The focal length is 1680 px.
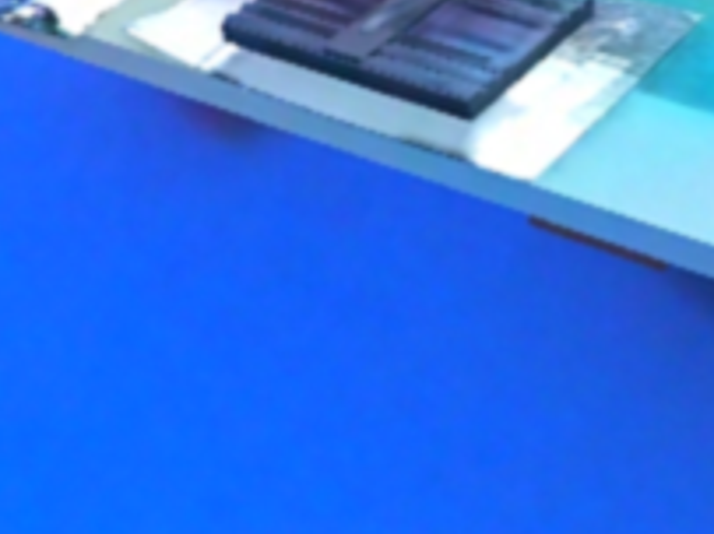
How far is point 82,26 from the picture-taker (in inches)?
51.12

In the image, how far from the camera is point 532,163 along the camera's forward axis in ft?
3.670

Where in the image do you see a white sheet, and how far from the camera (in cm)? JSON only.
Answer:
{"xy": [624, 29], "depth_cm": 125.1}

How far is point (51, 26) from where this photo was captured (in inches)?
51.20

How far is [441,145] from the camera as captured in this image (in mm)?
1140

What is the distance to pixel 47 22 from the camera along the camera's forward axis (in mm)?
1305
